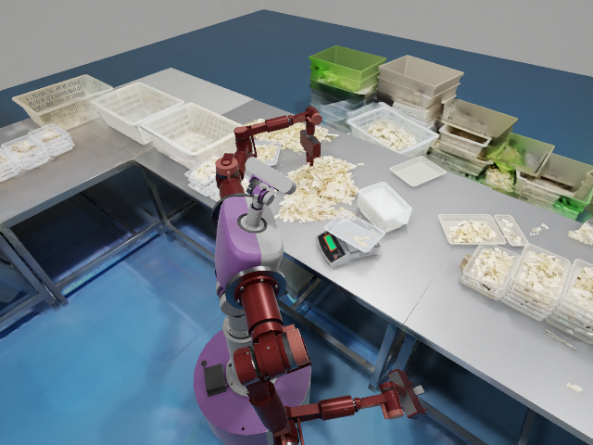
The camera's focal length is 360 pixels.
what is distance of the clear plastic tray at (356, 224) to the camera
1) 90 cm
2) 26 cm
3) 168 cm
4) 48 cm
3)
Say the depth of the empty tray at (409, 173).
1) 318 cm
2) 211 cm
2)
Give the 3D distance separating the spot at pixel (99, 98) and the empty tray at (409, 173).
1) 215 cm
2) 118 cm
1)
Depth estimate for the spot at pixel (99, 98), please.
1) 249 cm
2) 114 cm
1)
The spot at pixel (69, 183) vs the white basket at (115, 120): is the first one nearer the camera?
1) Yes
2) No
1)
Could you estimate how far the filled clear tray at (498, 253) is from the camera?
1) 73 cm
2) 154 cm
2)
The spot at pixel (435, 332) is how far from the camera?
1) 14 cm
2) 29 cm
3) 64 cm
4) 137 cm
4)
